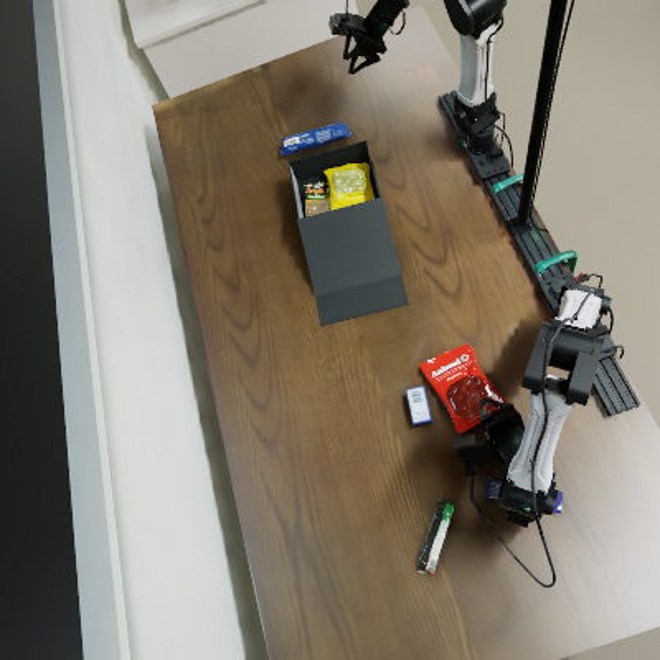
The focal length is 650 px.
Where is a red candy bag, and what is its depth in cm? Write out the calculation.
Pixel: (456, 368)
Opposite edges: (440, 399), (483, 374)
Apparent span = √((483 - 440)² + (399 - 374)²) = 50 px
Physical span ≈ 9.7 cm
Distance from the camera = focal length × physical span / apparent span = 650 × 9.7 / 50 = 126.1 cm
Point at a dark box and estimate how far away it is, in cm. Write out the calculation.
Pixel: (350, 274)
Opposite edges: (302, 243), (389, 222)
Apparent span = √((389 - 302)² + (243 - 222)²) = 89 px
Physical span ≈ 20.3 cm
Distance from the camera = focal length × physical span / apparent span = 650 × 20.3 / 89 = 148.3 cm
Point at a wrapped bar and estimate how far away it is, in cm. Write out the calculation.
Pixel: (433, 555)
Opposite edges: (424, 572), (448, 501)
Apparent span = √((448 - 424)² + (572 - 501)²) = 75 px
Physical span ≈ 13.2 cm
Distance from the camera = focal length × physical span / apparent span = 650 × 13.2 / 75 = 114.4 cm
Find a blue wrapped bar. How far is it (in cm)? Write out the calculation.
Pixel: (320, 141)
Opposite edges: (282, 147), (347, 129)
Apparent span = √((347 - 282)² + (147 - 129)²) = 67 px
Physical span ≈ 17.3 cm
Distance from the camera = focal length × physical span / apparent span = 650 × 17.3 / 67 = 167.8 cm
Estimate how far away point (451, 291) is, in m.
1.410
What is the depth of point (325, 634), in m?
1.156
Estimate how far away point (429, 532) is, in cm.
118.2
